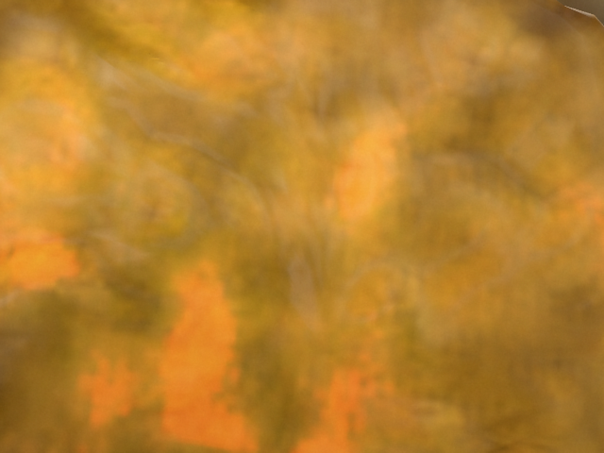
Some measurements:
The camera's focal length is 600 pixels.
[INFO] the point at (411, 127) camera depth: 8 cm
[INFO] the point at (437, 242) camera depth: 8 cm
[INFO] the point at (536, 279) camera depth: 7 cm
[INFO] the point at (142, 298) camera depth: 7 cm
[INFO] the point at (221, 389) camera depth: 7 cm
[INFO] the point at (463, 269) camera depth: 7 cm
